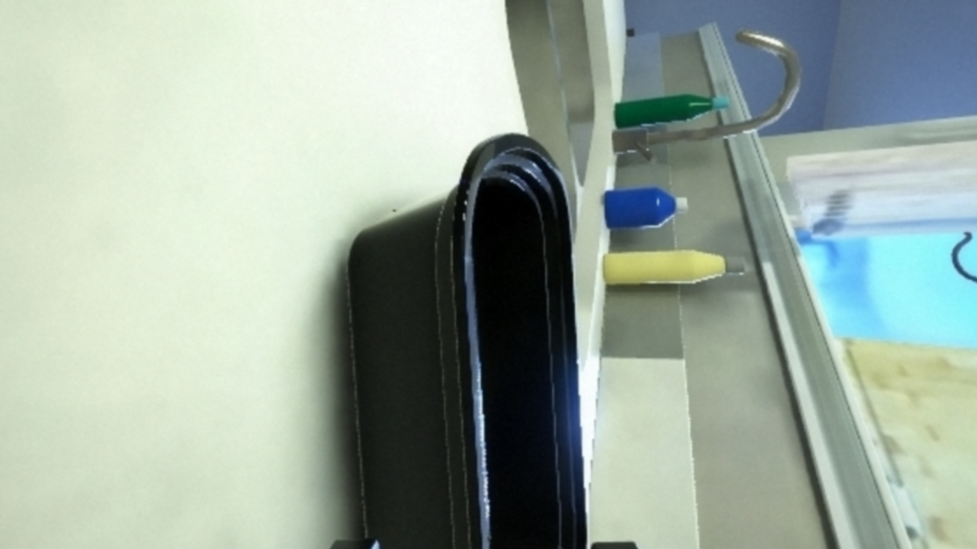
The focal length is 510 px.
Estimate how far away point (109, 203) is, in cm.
9.1
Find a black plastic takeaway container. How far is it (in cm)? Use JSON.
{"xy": [444, 453], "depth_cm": 13.9}
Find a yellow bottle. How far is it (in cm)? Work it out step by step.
Location: (689, 268)
Opposite edges: (603, 266), (744, 266)
Apparent size = 744 - 603 = 141 px
Actual size ≈ 19.6 cm
Distance from the camera = focal length * actual size / apparent size = 510 * 19.6 / 141 = 70.9 cm
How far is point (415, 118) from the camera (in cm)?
20.6
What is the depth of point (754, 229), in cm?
86.4
